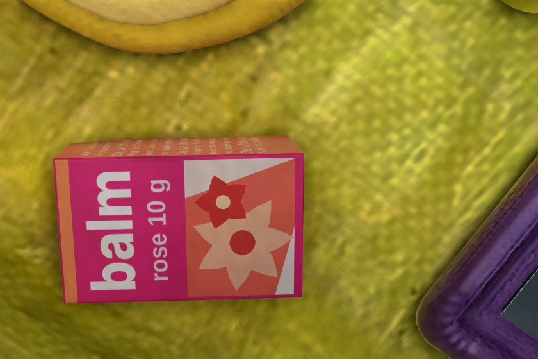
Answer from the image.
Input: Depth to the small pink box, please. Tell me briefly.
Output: 170mm or so.
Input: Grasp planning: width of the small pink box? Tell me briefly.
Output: Just about 53mm.
